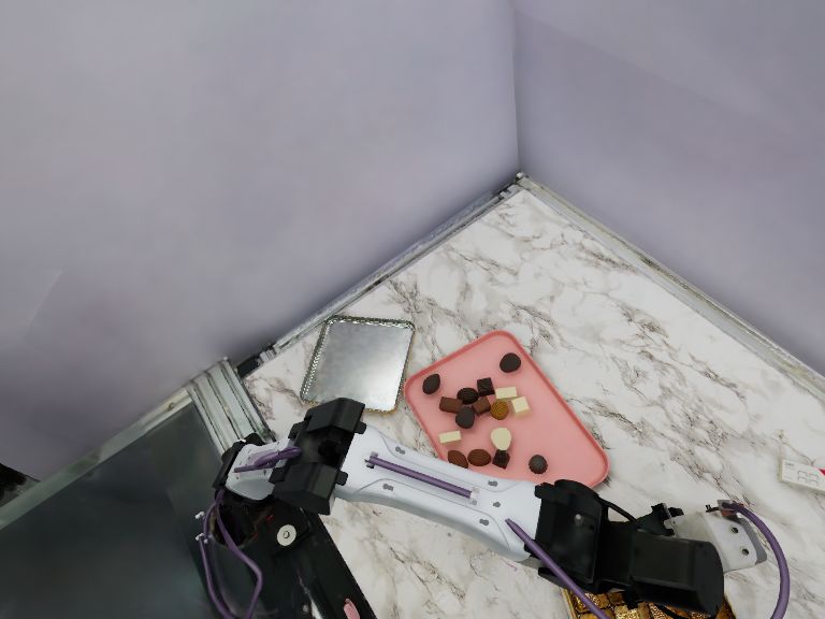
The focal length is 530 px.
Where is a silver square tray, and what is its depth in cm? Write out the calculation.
Location: (376, 359)
Edges: (311, 356), (407, 369)
Span in the image = sqrt((407 - 311)**2 + (369 - 356)**2) = 97 px
Physical span ~ 18.8 cm
Distance = focal length * physical span / span in the image = 530 * 18.8 / 97 = 102.7 cm
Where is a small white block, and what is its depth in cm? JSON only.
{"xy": [808, 474], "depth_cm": 72.8}
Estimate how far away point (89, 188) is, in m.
0.719
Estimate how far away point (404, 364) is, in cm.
96.2
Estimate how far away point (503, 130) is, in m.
1.099
